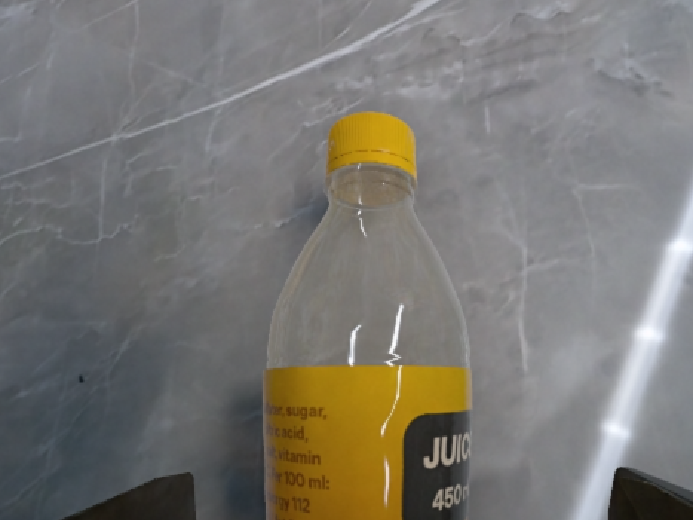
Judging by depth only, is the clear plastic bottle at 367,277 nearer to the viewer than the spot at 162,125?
yes
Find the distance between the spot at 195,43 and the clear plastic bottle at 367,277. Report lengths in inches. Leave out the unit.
6.7
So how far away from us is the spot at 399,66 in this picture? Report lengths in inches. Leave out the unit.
7.4
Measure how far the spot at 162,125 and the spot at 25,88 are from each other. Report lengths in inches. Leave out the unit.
2.9
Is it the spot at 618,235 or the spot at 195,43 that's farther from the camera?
spot at 195,43
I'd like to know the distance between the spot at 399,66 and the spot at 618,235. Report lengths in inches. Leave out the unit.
4.7
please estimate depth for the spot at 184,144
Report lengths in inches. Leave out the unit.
7.6
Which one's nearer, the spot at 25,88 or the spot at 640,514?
spot at 640,514
